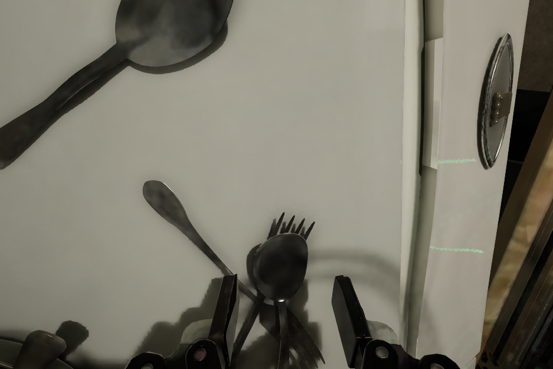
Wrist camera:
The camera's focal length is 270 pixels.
Q1. How far should the end effector advance along its axis to be level with pixel [441, 85]?
a: 16.2 cm
b: 8.3 cm
A1. b: 8.3 cm

Q2. Distance the end effector must still advance to come level with pixel [549, 186]?
a: 18.1 cm
b: 80.6 cm
c: 38.2 cm
A2. a: 18.1 cm

Q3. Left of the end effector or right of it, where's the white slab @ [457, 187]?
a: left
b: right
A3. b: right

Q4. Am I closer to the large spoon @ [162, 33] or to the spoon @ [277, 254]?
a: the large spoon
b: the spoon
A4. b: the spoon

Q5. How far is pixel [462, 9] from the end effector fingertips?
a: 196.4 cm
b: 19.7 cm
c: 91.3 cm
d: 42.4 cm
A5. b: 19.7 cm

Q6. What's the lateral misalignment of pixel [549, 186] relative to the jaws?
a: right 32.1 cm
b: left 32.1 cm
A6. a: right 32.1 cm

